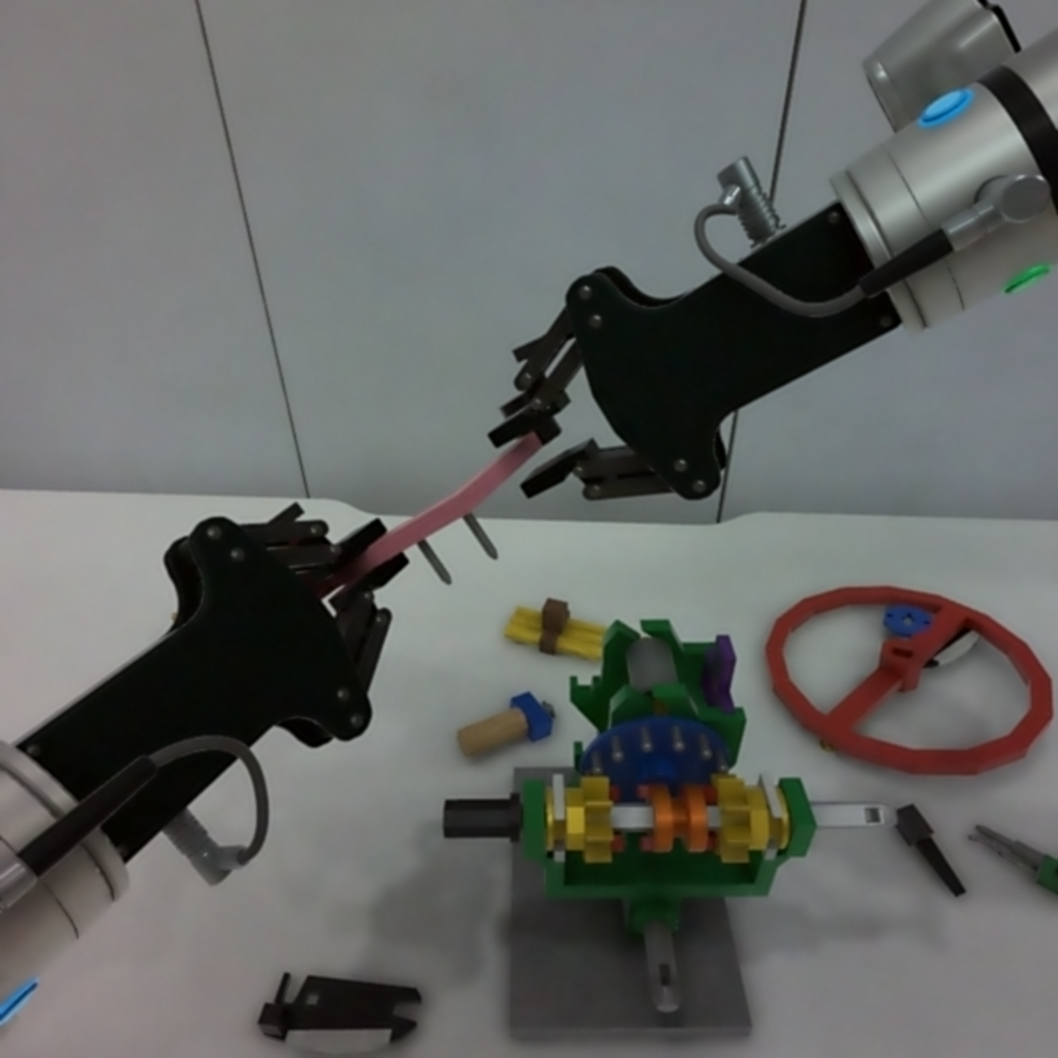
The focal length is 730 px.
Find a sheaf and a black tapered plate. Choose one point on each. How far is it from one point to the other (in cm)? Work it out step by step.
Sheaf: pixel (558, 637), depth ≈ 54.4 cm
Black tapered plate: pixel (343, 1007), depth ≈ 35.2 cm
Difference in the image plane ≈ 18.6 cm
Depth difference = 54.4 − 35.2 = 19.2 cm
Total distance = √(difference in the image plane² + depth difference²) = √(18.6² + 19.2²) = 26.7 cm
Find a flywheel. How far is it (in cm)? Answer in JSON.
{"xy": [965, 630], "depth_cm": 53.8}
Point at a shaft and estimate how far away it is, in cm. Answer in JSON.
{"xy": [500, 812], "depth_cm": 32.0}
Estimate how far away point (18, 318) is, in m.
0.638
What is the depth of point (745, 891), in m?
0.344
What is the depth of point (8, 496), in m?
0.731
